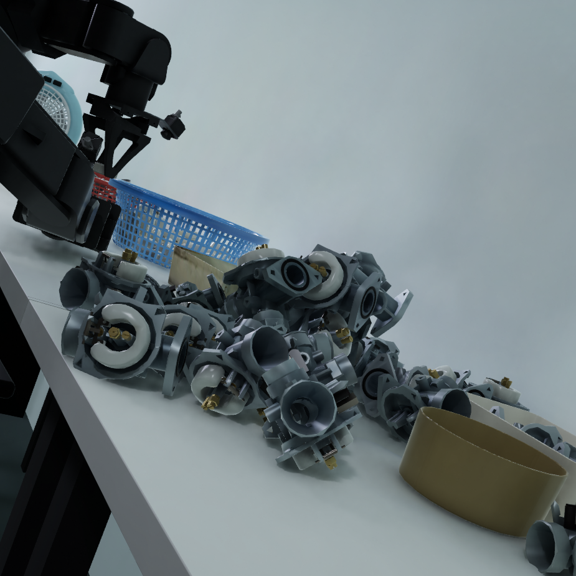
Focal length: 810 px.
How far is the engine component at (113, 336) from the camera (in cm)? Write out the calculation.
Actual span ≈ 8.6 cm
Opposite edges: (66, 319), (184, 362)
Span in pixels = √((184 - 66)² + (362 - 319)²) = 126 px
Depth = focal length × actual span / span in pixels = 810 × 8.6 / 126 = 55.3 cm
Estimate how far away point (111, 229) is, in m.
1.07
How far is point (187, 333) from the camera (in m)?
0.56
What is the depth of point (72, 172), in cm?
88.4
